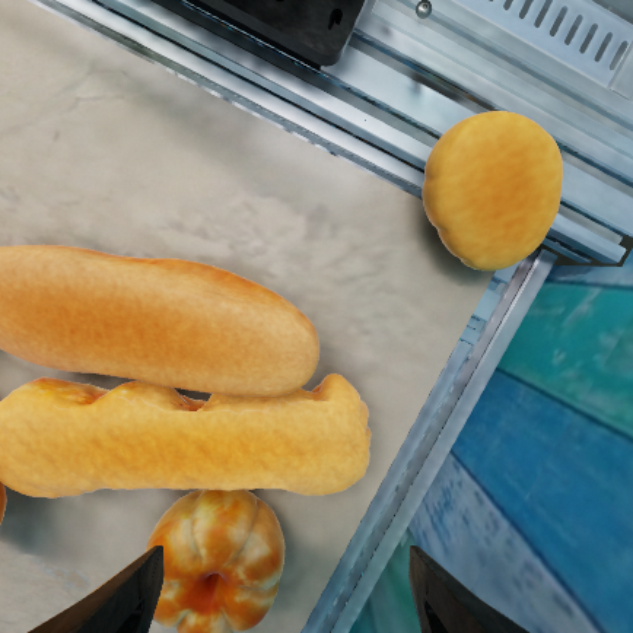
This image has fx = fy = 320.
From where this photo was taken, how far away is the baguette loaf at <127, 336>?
15.5 cm

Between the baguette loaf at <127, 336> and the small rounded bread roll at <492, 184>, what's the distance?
19.9 cm

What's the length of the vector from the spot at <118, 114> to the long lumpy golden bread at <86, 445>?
19.3 cm

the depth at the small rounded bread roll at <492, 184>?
16.1 cm

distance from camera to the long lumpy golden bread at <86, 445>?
17.1 cm

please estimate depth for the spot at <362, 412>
19.6 cm

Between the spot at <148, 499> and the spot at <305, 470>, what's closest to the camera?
the spot at <305, 470>

